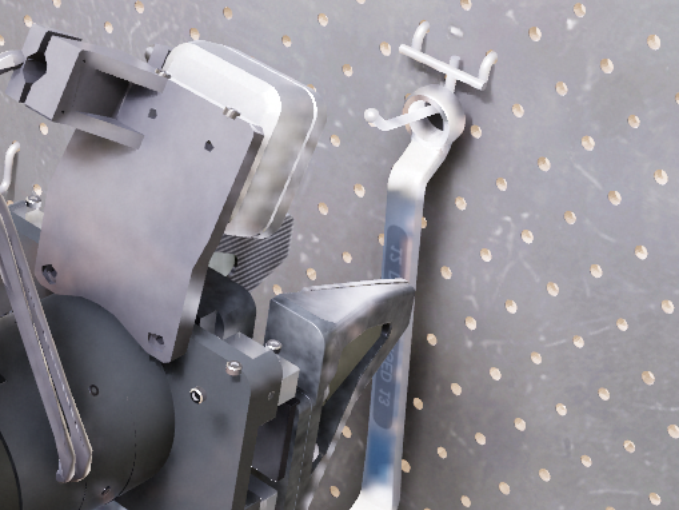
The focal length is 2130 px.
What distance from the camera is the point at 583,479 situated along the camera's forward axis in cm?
67.3

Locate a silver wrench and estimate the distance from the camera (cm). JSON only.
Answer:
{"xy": [427, 158], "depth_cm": 65.4}

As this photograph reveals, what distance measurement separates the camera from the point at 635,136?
0.621 m

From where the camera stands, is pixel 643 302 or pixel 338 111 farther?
pixel 338 111

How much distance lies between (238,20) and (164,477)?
18.7 centimetres

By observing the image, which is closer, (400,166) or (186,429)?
(186,429)

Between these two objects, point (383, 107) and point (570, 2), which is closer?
point (570, 2)

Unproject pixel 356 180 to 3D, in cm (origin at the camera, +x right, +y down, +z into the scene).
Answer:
(0.6, -2.4, 69.3)

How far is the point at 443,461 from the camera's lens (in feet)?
2.320

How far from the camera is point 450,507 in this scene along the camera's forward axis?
0.712m

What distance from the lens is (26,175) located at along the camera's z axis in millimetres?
792

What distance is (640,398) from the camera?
649mm

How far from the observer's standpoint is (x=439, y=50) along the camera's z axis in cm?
65.6

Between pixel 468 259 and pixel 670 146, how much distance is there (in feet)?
0.284

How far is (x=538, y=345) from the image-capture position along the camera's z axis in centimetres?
66.7

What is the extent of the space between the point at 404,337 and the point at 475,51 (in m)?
0.097

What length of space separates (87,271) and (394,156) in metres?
0.149

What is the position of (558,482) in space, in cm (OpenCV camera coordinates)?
(7.0, 7.2, 68.0)
